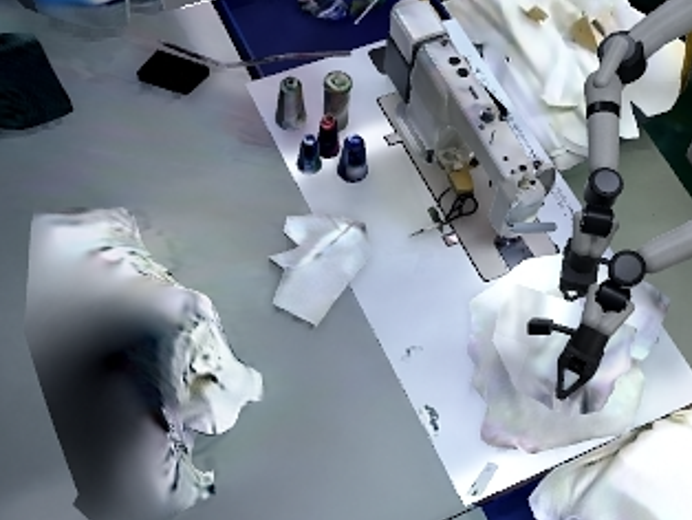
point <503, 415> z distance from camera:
2.02 meters.
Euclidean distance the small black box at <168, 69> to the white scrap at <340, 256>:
0.61 meters.
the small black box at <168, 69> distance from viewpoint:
2.39 meters.
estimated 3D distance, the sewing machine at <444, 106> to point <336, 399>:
0.64 meters.
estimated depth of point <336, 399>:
2.03 meters.
